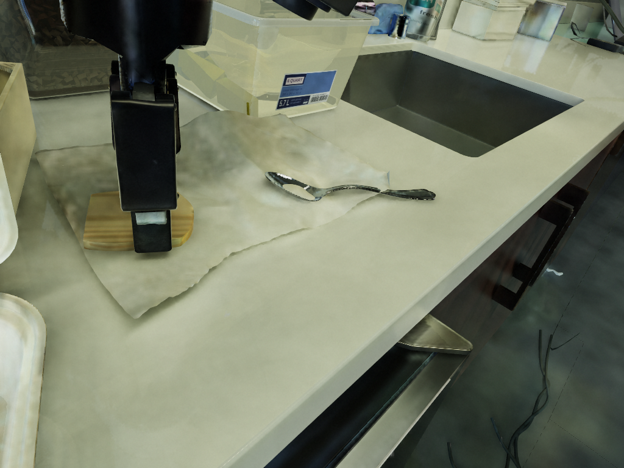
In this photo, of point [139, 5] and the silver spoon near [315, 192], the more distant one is the silver spoon near [315, 192].
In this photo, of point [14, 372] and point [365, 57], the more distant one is point [365, 57].
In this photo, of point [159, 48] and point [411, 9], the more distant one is point [411, 9].
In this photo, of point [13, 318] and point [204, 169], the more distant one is point [204, 169].
